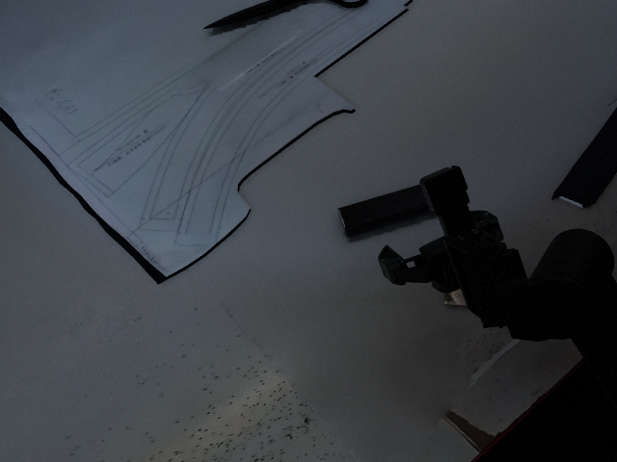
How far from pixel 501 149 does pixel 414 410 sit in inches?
17.62

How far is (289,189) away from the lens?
1629mm

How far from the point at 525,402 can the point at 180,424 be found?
0.45 meters

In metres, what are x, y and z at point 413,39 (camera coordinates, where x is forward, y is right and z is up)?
(1.773, 0.172, 0.315)

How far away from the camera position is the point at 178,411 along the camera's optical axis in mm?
1438

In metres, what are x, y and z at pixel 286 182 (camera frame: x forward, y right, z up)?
(1.637, -0.033, 0.074)

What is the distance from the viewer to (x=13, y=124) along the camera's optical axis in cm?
178.0

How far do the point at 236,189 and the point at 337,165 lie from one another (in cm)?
15.8

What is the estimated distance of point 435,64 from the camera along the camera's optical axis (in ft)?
5.70

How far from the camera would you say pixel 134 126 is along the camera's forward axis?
1736mm

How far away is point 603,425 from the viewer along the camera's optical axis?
2.25m

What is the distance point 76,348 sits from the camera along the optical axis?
4.974 feet

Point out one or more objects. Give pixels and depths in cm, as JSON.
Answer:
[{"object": "long thin black strip", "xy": [126, 246], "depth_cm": 160.5}, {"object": "black fabric scissors", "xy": [252, 12], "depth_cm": 182.5}, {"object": "black rectangular bar", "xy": [372, 210], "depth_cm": 155.7}]

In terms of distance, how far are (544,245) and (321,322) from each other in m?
0.33

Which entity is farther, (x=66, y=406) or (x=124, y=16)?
(x=124, y=16)

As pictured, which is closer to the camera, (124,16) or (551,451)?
(124,16)

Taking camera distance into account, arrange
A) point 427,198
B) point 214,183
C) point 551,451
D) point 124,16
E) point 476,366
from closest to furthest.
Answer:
point 427,198, point 476,366, point 214,183, point 124,16, point 551,451

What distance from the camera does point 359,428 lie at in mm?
1389
